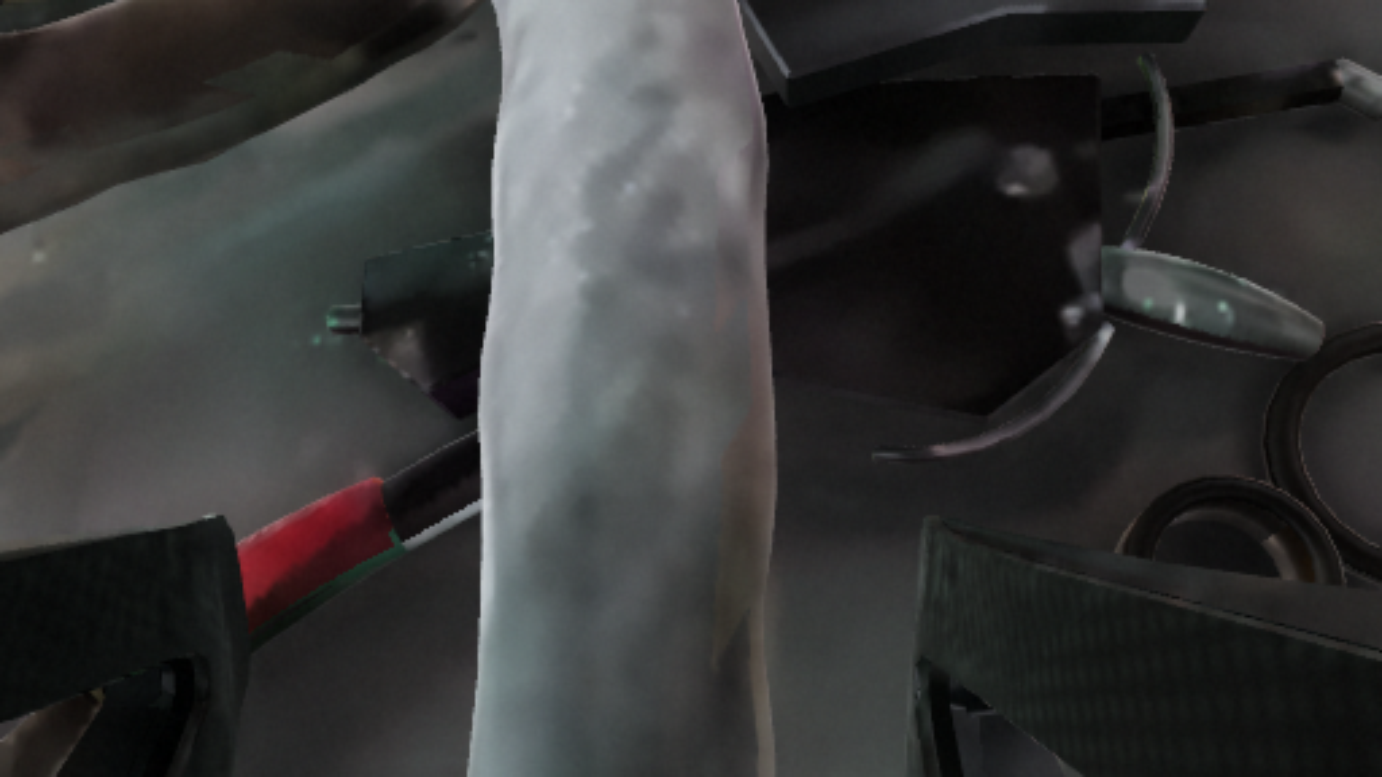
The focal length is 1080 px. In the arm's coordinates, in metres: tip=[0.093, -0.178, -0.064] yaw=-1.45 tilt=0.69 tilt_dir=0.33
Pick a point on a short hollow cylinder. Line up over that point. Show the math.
Short hollow cylinder: pixel (1261, 505)
Where the gripper would land: (598, 616)
Offset right in the image ~ 0.082 m
Offset up in the image ~ 0.025 m
Image right, in the arm's axes = (cos(yaw), sin(yaw)) = (cos(-1.45), sin(-1.45)) = (0.121, -0.993)
Image up, in the arm's axes = (-sin(yaw), cos(yaw)) = (0.993, 0.121)
Move = offset right * image right + offset up * image up = 0.082 * (0.121, -0.993) + 0.025 * (0.993, 0.121) = (0.035, -0.078) m
Target = tip + move = (0.093, -0.178) + (0.035, -0.078) = (0.128, -0.256) m
Length of the move = sqrt(0.035**2 + (-0.078)**2) = 0.085 m
Lined up already (within 0.02 m)? 0.085 >= 0.02, so no
